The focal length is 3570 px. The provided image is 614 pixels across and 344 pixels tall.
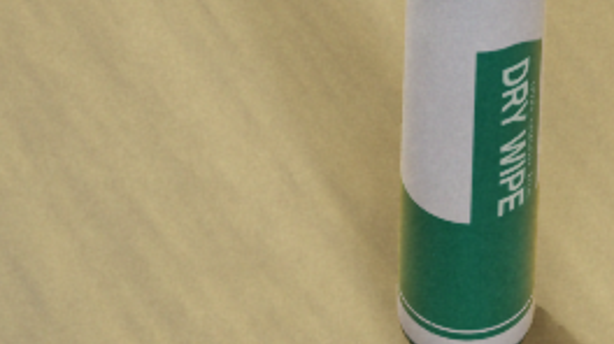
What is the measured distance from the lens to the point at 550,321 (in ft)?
1.613

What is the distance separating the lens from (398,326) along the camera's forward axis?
492 millimetres

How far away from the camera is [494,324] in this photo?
1.570 feet

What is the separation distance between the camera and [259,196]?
1.661ft

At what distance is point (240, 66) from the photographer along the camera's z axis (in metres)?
0.522

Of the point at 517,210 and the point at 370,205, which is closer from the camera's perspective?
the point at 517,210

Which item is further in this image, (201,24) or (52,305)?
(201,24)

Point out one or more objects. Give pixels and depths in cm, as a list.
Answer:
- marker (450,256): 46.7 cm

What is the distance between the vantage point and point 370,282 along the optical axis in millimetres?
496

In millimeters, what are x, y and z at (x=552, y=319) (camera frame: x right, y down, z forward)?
(34, 20, 492)

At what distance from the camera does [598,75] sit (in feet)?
1.705

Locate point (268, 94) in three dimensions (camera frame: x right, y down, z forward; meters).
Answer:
(-0.006, -0.011, 0.518)

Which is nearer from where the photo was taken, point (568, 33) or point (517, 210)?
point (517, 210)

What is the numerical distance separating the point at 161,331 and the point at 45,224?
0.083 ft

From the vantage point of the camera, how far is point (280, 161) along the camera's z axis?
510mm

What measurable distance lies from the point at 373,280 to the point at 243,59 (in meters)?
0.045

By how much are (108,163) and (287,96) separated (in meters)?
0.028
